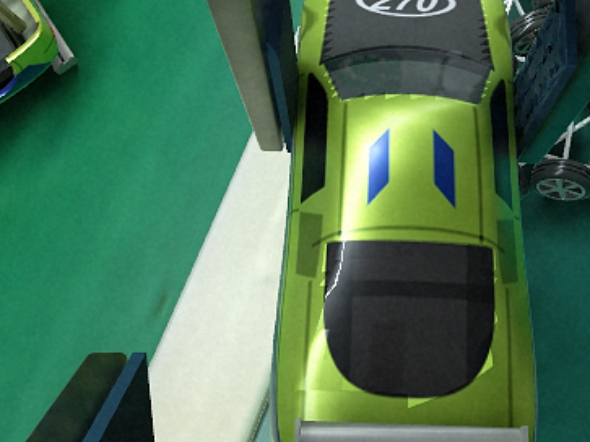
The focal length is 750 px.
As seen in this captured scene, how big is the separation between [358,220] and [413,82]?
0.038 meters

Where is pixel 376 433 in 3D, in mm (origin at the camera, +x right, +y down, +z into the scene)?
(14, 37, 132)

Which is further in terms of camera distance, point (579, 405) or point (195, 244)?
point (195, 244)

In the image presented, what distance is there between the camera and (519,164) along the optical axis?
0.247 metres

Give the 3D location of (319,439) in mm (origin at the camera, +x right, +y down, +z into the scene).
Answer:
(4, 38, 132)

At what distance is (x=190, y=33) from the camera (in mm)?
311

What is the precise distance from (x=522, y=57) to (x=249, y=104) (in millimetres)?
142

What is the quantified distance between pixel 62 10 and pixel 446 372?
0.253m

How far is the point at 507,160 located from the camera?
0.534ft

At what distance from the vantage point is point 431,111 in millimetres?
156

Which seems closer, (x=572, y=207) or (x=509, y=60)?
(x=509, y=60)

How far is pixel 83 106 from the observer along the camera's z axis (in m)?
0.310

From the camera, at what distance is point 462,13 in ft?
0.602

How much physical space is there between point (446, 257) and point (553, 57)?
0.151ft

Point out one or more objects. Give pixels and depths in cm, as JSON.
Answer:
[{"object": "green toy car", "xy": [413, 142], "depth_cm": 15.2}, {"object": "wheel axle", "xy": [548, 184], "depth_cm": 24.6}]

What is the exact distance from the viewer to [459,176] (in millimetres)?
148

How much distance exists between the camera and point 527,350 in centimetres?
14.6

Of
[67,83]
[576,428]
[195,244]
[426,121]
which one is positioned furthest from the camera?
[67,83]
